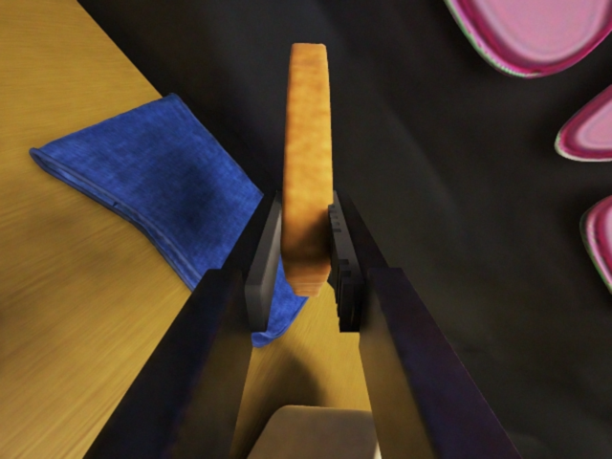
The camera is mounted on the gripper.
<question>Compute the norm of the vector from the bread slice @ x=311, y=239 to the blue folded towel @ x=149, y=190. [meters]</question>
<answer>0.295</answer>
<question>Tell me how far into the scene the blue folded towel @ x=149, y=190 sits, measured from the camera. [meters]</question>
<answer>0.301</answer>
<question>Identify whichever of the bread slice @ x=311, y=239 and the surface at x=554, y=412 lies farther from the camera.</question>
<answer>surface at x=554, y=412</answer>
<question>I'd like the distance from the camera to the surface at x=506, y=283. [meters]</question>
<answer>0.288</answer>
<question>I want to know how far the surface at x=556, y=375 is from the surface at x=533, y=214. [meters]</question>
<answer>0.332</answer>
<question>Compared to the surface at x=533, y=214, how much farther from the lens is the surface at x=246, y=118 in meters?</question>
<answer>0.205</answer>
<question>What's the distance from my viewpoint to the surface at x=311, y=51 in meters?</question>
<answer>0.112</answer>
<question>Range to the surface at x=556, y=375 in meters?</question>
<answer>0.379</answer>
